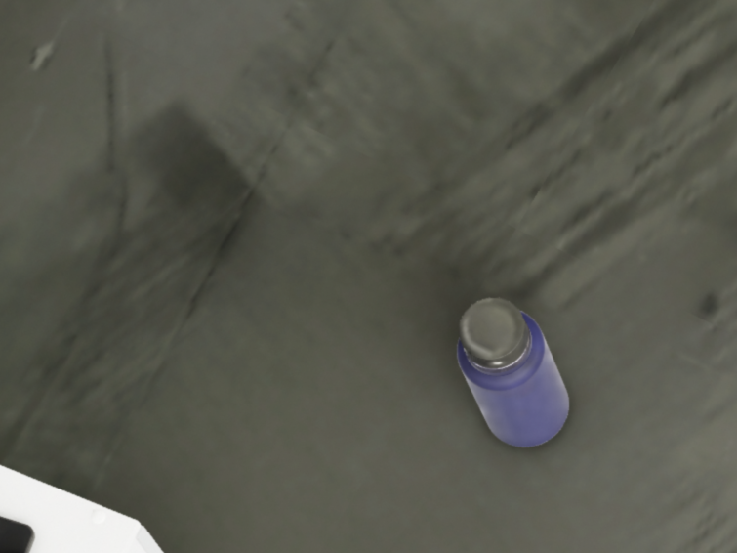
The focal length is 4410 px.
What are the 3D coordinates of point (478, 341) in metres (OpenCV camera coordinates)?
(0.111, 0.065, 4.423)

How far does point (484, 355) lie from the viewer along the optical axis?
441.7 centimetres

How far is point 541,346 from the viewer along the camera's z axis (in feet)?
14.650

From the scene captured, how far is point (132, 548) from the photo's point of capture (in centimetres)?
402.9

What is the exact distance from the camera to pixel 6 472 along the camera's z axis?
405.5 cm

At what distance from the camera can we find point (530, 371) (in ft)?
14.624

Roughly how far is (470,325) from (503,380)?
0.226ft

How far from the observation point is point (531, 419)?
14.926 feet

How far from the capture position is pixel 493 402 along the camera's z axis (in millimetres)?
4499

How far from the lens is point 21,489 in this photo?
404.6 cm

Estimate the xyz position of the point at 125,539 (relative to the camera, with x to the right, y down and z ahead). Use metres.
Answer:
(-0.221, 0.239, 4.008)

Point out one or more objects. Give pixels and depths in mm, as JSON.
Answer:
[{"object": "blue bottle", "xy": [526, 405], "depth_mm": 4513}]
